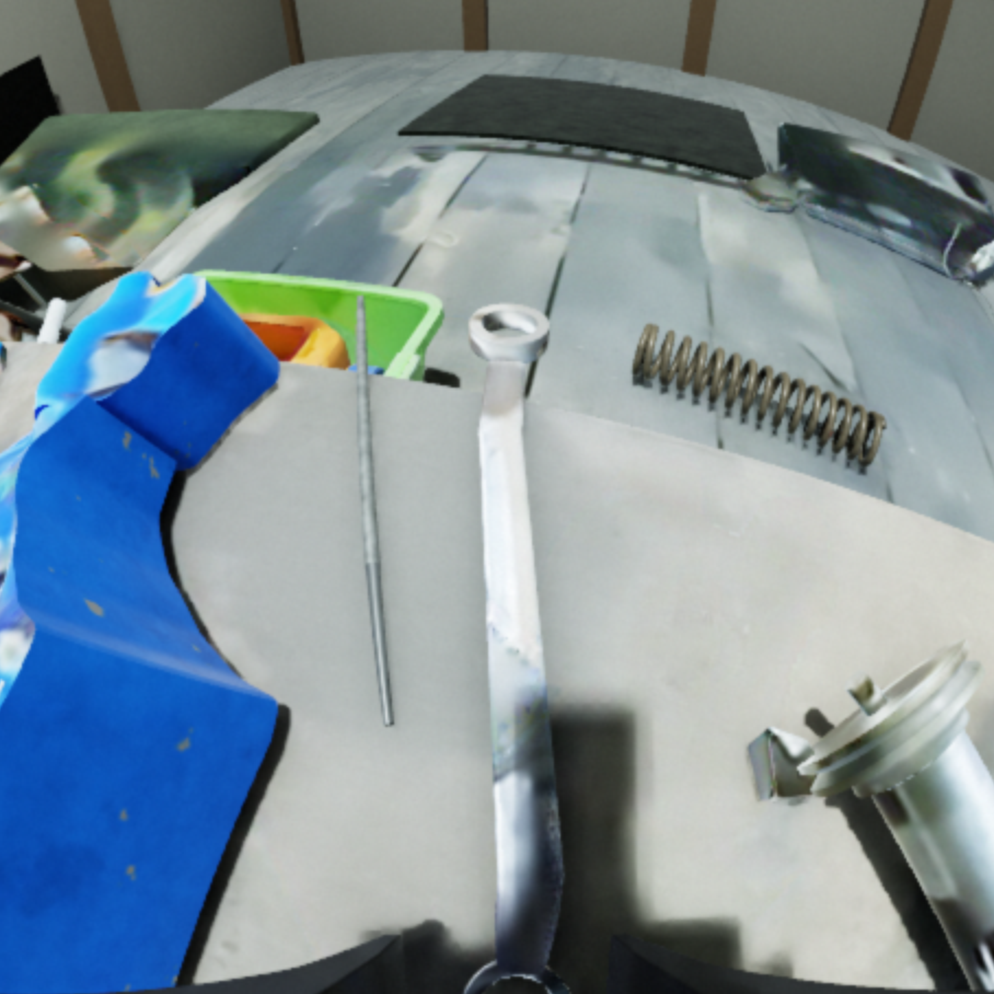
Prompt: Tell me the sideways offset of the thin silver rod relative to the end effector. Answer in meters. Leave out the unit. Positive means left.
Response: +0.039

Prompt: Tell me the sideways offset of the chrome ring wrench relative to the end effector. Answer in meters. Leave out the unit. Positive means left.
Response: -0.005

Prompt: Tell me the sideways offset of pixel (331,353) relative to the end effector. Answer in meters. Leave out the unit. Count left as positive.
Response: +0.130

Prompt: Tell me the sideways offset of pixel (883,922) relative to the end effector. Answer in meters. Leave out the unit. Use signs: + is left.
Response: -0.096

Prompt: Ignoring left-right and up-down, how far ahead of the fingers along the tool axis is pixel (883,922) in meters? Leave out the unit.
Response: 0.021

Prompt: How far ahead of the fingertips, in the direction they point, is the thin silver rod in meters? Leave out the unit.
Response: 0.068

Prompt: I want to point straight at the thin silver rod. In my camera view, up or down?
Response: up

Prompt: Tell me the along-axis distance from the gripper's tips to the chrome ring wrench. Answer in meters. Leave out the unit.
Response: 0.014

